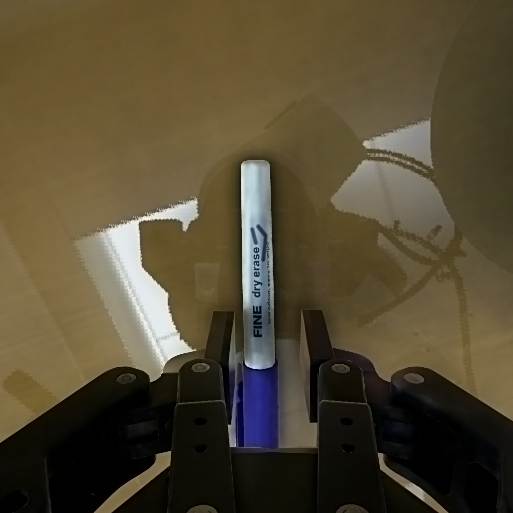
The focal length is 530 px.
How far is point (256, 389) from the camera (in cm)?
19.2
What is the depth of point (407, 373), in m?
0.140
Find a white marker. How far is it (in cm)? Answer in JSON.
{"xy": [253, 237], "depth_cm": 17.6}
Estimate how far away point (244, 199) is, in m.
0.174
